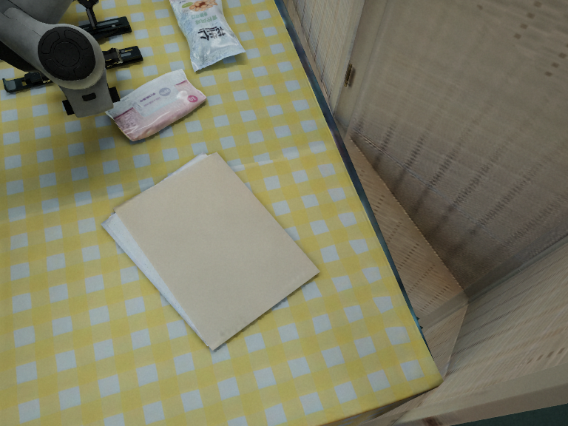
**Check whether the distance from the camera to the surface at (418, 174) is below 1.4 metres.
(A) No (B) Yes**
B

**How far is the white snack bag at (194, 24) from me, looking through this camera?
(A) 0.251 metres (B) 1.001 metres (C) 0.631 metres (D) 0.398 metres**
B

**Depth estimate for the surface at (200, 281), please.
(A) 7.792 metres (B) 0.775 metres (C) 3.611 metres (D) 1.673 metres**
B

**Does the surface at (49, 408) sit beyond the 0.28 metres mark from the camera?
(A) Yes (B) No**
A

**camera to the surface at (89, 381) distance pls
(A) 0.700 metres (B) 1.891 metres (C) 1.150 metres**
A

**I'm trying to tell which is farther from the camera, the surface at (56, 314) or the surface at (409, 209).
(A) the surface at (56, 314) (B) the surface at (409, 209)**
B

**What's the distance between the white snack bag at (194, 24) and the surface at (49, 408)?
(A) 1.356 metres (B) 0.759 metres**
B

